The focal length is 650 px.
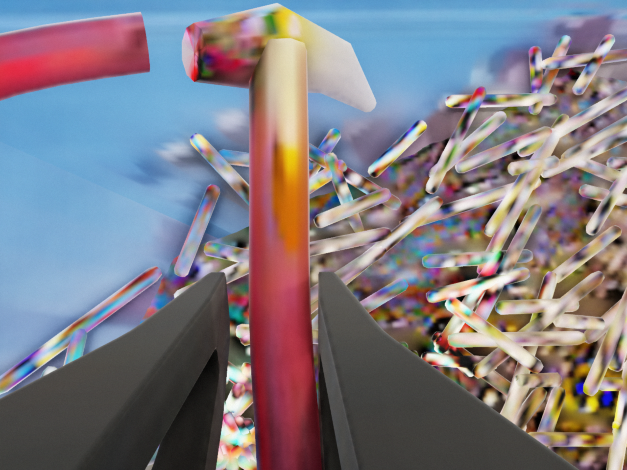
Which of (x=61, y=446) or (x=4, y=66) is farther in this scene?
(x=4, y=66)

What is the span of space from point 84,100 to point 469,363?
13.5cm

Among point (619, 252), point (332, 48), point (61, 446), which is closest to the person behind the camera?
point (61, 446)

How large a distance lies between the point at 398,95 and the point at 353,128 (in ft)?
0.07

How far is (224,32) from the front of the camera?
0.376ft

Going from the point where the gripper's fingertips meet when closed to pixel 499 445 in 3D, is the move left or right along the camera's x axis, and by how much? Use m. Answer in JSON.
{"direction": "right", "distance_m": 0.023}

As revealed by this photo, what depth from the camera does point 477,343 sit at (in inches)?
7.19

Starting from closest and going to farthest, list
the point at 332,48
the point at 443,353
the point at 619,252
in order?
the point at 332,48 < the point at 443,353 < the point at 619,252

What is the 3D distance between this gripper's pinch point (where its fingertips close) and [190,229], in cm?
7.2

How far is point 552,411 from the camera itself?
18.6 cm

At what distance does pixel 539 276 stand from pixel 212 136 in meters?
0.11

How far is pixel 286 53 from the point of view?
0.382ft

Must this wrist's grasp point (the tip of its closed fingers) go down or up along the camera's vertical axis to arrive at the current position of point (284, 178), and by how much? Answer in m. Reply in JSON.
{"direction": "up", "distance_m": 0.022}

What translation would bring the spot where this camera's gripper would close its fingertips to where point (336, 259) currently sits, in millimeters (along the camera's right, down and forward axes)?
(14, -5, 75)

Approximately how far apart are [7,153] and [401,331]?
0.406 ft

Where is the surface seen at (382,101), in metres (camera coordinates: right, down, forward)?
(0.022, -0.043, 0.211)

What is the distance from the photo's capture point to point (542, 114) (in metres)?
0.22

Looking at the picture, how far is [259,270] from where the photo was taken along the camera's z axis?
0.366ft

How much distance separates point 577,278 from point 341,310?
13.8cm

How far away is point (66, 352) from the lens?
171 mm

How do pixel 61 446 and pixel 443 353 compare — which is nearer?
pixel 61 446

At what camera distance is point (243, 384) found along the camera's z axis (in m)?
0.18

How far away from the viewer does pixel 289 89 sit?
11.5 cm

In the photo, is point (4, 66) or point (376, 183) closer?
point (4, 66)

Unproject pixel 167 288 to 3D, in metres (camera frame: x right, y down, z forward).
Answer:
(-0.041, 0.015, 0.184)

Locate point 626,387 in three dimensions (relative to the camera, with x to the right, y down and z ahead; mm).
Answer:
(90, 44, 188)

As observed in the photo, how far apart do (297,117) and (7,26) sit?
11.9 cm
